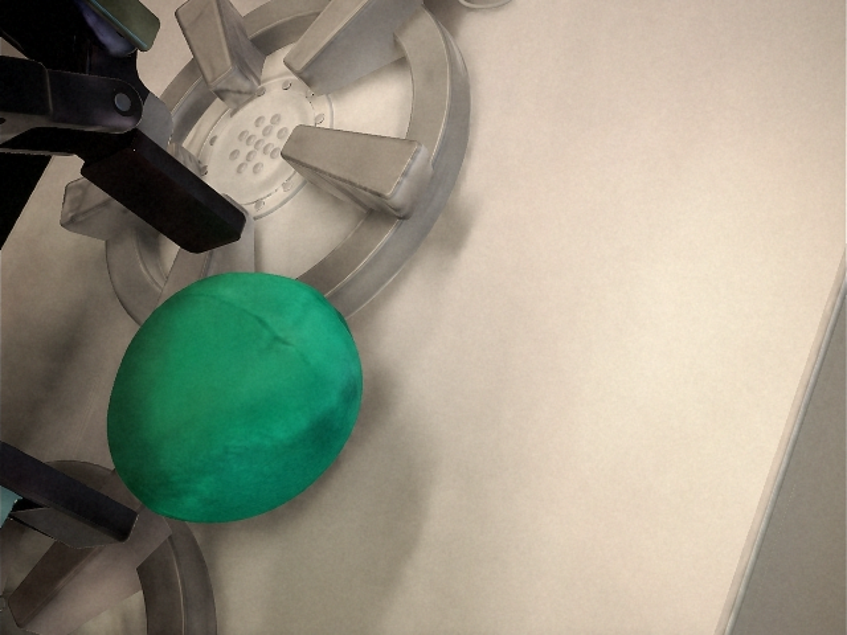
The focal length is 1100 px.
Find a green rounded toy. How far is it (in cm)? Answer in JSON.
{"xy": [208, 405], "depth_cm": 23.6}
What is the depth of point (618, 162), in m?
0.280
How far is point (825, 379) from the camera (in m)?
0.237
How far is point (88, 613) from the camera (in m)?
0.290
